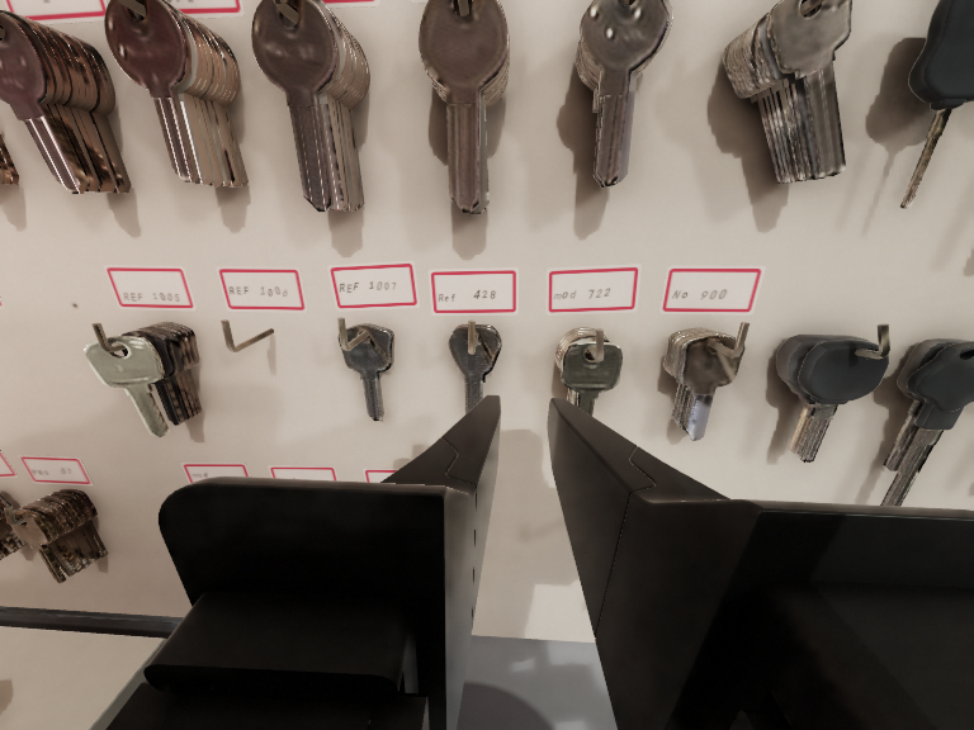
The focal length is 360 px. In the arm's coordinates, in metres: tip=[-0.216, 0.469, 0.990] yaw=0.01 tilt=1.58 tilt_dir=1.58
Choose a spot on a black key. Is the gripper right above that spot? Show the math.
Black key: at (950, 387)
Going straight down, the gripper lands: below the picture
Gap right in the picture ≈ 0.163 m
Gap up in the picture ≈ 0.029 m
Picture right, in the arm's axes = (cos(yaw), sin(yaw)) = (cos(0.01), sin(0.01)) = (1.000, 0.010)
Picture up, in the arm's axes = (-sin(yaw), cos(yaw)) = (-0.010, 1.000)
Move = gap right × picture right + gap up × picture up = 0.163 × (1.000, 0.010) + 0.029 × (-0.010, 1.000) = (0.163, 0.031) m
New position = tip + move = (-0.216, 0.469) + (0.163, 0.031) = (-0.053, 0.500) m
Length of the move = √(0.163² + 0.031²) = 0.166 m
Lined up (within 0.02 m)? 0.166 ≥ 0.02, so no
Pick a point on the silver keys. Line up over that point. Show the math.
Silver keys: at (357, 89)
Going straight down, the gripper lands: below the picture
Gap right in the picture ≈ -0.057 m
Gap up in the picture ≈ 0.046 m
Picture right, in the arm's axes = (cos(yaw), sin(yaw)) = (cos(0.01), sin(0.01)) = (1.000, 0.010)
Picture up, in the arm's axes = (-sin(yaw), cos(yaw)) = (-0.010, 1.000)
Move = gap right × picture right + gap up × picture up = -0.057 × (1.000, 0.010) + 0.046 × (-0.010, 1.000) = (-0.057, 0.045) m
New position = tip + move = (-0.216, 0.469) + (-0.057, 0.045) = (-0.273, 0.514) m
Length of the move = √((-0.057)² + 0.045²) = 0.073 m
Lined up before the move (within 0.02 m)? 0.073 ≥ 0.02, so no
